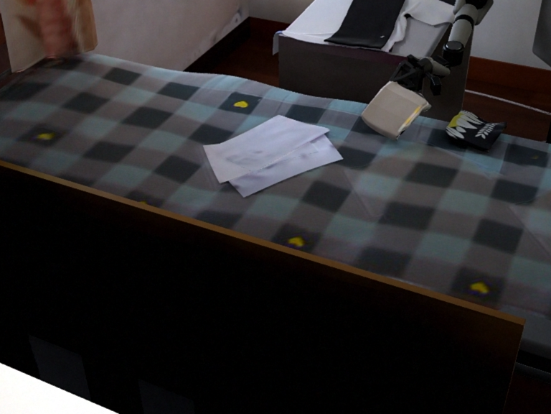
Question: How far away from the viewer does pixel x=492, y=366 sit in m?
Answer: 1.56 m

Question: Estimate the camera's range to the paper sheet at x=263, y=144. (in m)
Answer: 2.32 m

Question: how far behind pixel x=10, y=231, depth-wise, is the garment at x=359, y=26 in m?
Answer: 0.65 m

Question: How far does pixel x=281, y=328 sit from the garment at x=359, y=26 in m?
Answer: 1.31 m

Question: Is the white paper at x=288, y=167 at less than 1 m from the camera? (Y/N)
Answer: N

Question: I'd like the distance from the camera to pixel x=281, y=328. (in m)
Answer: 1.78 m

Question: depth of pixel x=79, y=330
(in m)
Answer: 2.17 m

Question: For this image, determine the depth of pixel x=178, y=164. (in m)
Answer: 2.24 m

